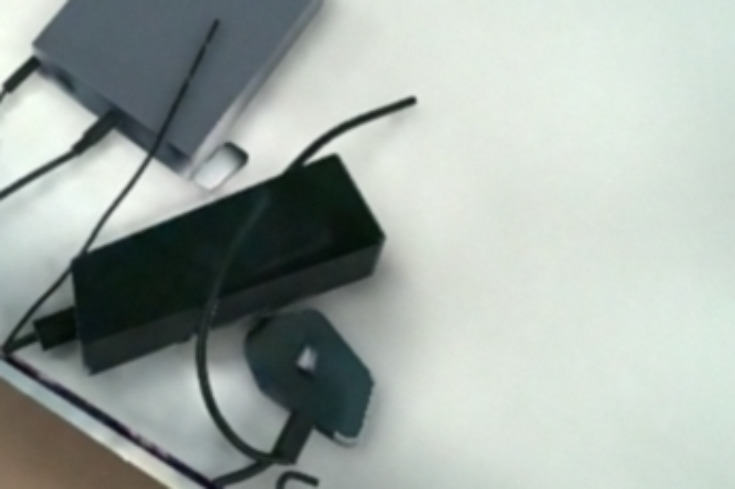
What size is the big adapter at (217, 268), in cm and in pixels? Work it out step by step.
Physical span ≈ 23.2 cm
Endpoints: (38, 340), (369, 208)
Span in pixels = √((369 - 38)² + (340 - 208)²) = 356 px
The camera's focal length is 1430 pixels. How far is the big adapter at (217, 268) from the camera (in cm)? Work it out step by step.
Depth = focal length × physical span / span in pixels = 1430 × 23.2 / 356 = 93.2 cm
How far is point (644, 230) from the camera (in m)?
1.014
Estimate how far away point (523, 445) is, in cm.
93.0
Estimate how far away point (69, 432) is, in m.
0.901
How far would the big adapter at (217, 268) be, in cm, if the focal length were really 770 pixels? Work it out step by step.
Depth = focal length × physical span / span in pixels = 770 × 23.2 / 356 = 50.2 cm
